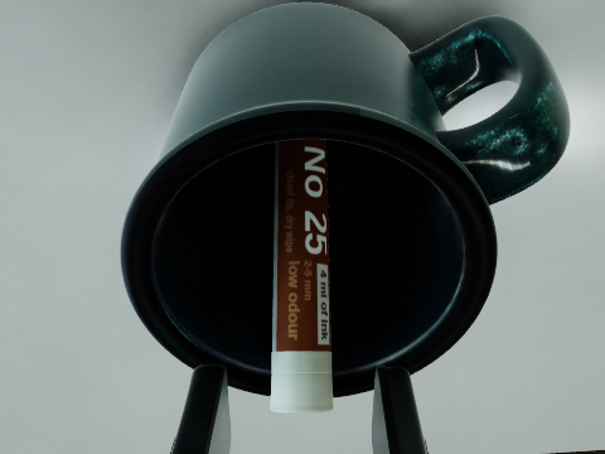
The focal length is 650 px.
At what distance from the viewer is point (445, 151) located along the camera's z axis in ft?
0.527

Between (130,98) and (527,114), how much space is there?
15.2cm

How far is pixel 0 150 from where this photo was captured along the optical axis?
267 millimetres

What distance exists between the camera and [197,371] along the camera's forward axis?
0.456ft

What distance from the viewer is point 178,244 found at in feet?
0.705

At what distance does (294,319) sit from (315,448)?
217 millimetres

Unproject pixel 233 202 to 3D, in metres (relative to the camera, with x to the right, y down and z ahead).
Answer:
(-0.028, -0.010, 0.267)

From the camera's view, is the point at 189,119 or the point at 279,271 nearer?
the point at 189,119

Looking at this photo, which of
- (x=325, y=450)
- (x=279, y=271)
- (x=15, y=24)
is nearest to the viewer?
(x=279, y=271)

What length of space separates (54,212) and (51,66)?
6.8 cm

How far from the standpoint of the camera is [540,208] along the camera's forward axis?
0.285 m

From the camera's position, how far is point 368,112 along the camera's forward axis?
155 mm

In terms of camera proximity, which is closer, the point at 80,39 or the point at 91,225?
the point at 80,39

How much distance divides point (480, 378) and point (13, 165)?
25.4 cm

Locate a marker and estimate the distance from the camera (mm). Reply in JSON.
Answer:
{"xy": [301, 290], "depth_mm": 200}

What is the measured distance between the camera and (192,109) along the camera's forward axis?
18.8 cm

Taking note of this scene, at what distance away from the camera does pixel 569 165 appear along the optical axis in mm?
272

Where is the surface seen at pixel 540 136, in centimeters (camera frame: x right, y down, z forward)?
(6.3, -2.4, 17.3)
